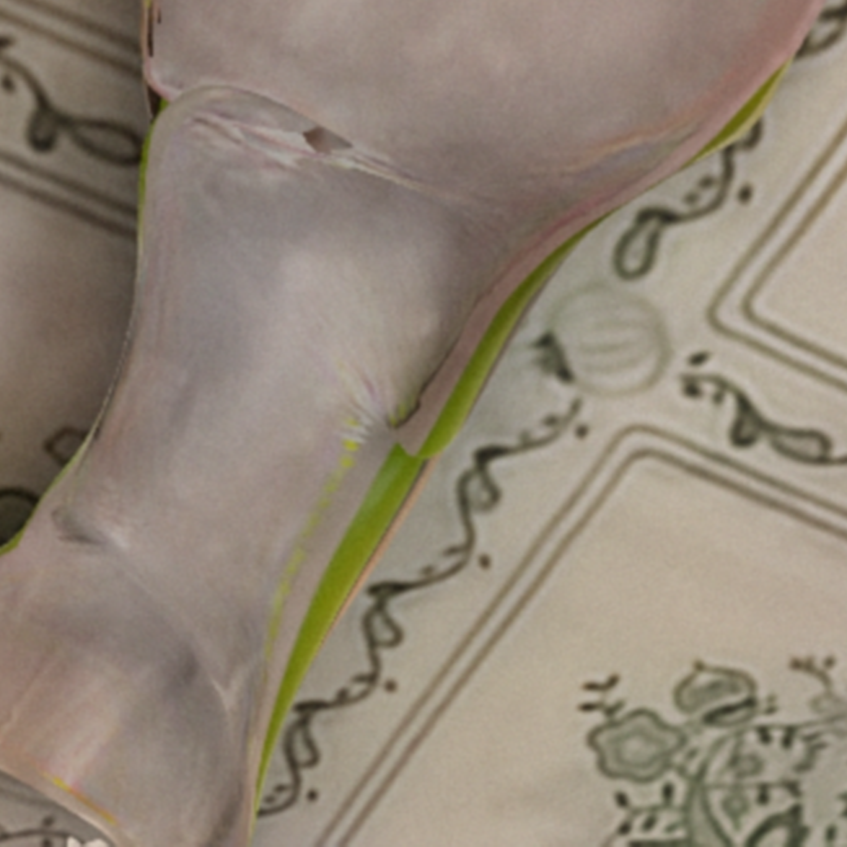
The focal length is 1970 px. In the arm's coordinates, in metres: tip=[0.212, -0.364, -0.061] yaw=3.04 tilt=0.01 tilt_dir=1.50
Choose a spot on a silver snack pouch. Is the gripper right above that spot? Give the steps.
Silver snack pouch: at (407, 247)
Spot straight below the gripper: (216, 376)
Gap right in the image ≈ 0.016 m
Gap up in the image ≈ 0.014 m
Image right, in the arm's axes = (cos(yaw), sin(yaw)) = (cos(3.04), sin(3.04)) = (-0.995, 0.101)
Image up, in the arm's axes = (-sin(yaw), cos(yaw)) = (-0.101, -0.995)
Move = gap right × image right + gap up × image up = 0.016 × (-0.995, 0.101) + 0.014 × (-0.101, -0.995) = (-0.017, -0.012) m
New position = tip + move = (0.212, -0.364) + (-0.017, -0.012) = (0.195, -0.376) m
Distance to move = √((-0.017)² + (-0.012)²) = 0.021 m
Lined up (within 0.02 m)? 0.021 ≥ 0.02, so no
